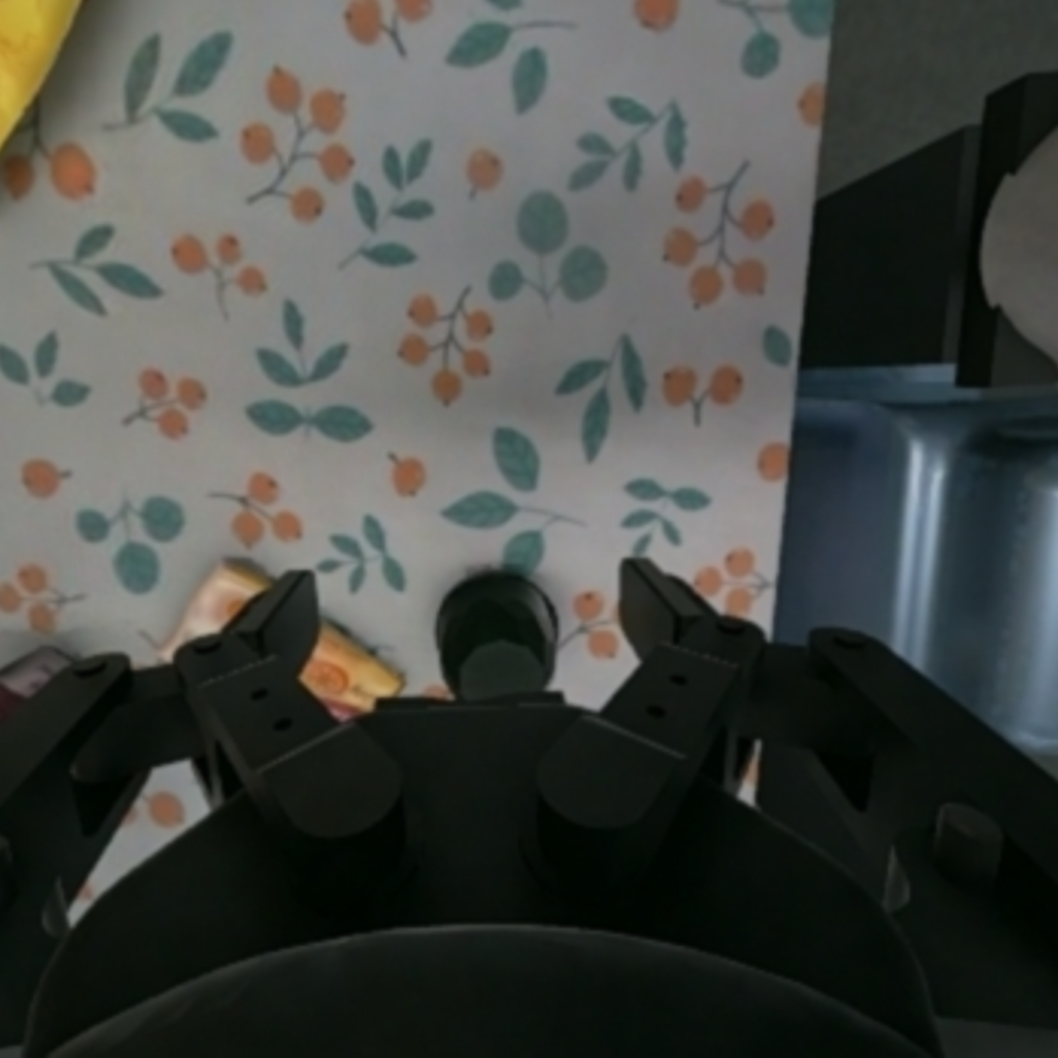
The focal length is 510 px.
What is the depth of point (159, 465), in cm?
33.9
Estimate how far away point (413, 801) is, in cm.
6.3
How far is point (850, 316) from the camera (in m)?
0.406
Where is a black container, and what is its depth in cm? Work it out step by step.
Pixel: (489, 635)
Endpoints: (439, 638), (554, 638)
Span in the image = 554 - 439 = 115 px
Physical span ≈ 6.8 cm
Distance from the camera = focal length · physical span / span in the image = 510 · 6.8 / 115 = 30.2 cm
